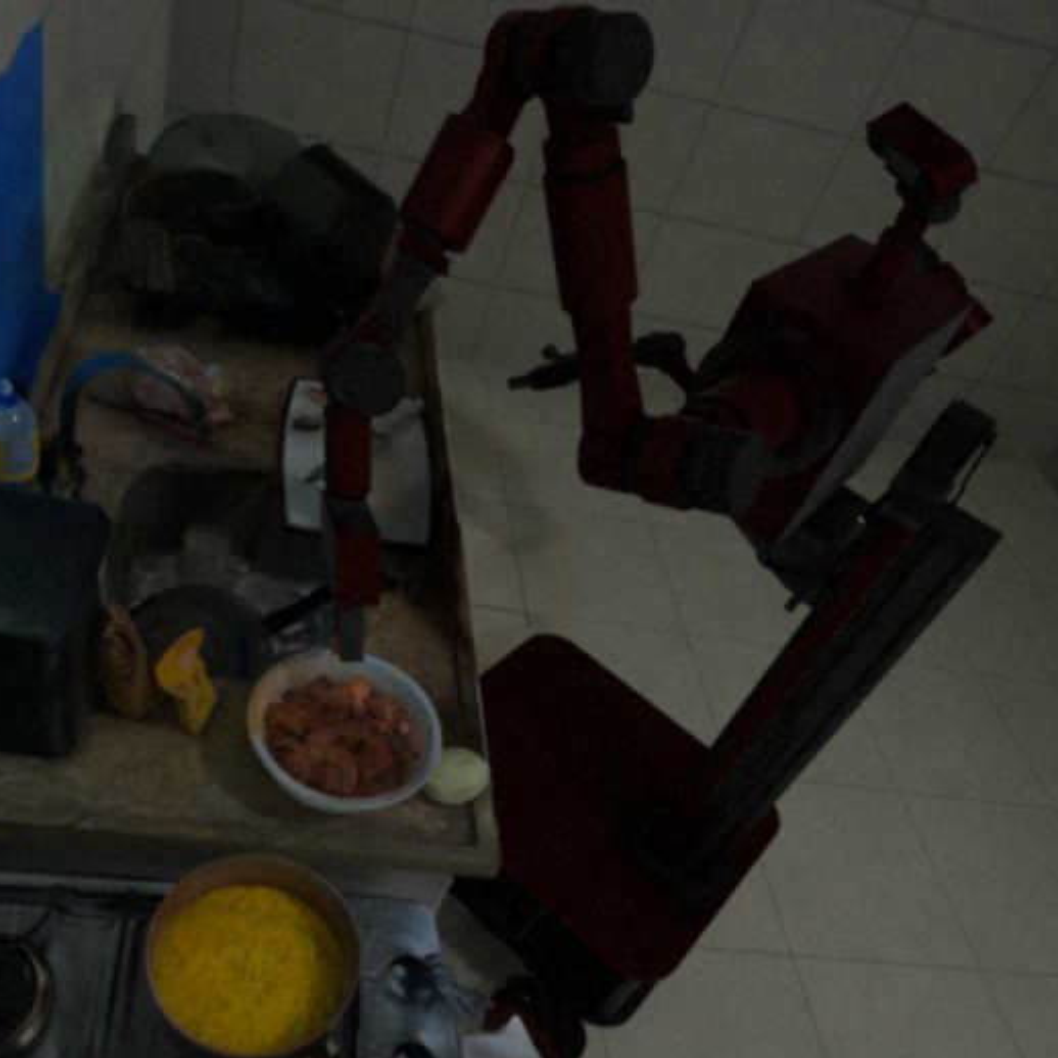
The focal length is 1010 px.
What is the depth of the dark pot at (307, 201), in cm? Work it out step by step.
Physical size: about 22.0 cm
Edges: (263, 274), (353, 165)
Apparent size = sqrt((353 - 263)^2 + (274 - 165)^2) = 141 px
Distance from the camera = focal length * physical size / apparent size = 1010 * 22.0 / 141 = 157.6 cm
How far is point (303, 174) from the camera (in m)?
1.550
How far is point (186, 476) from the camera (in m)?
1.437
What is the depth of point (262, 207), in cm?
154.1
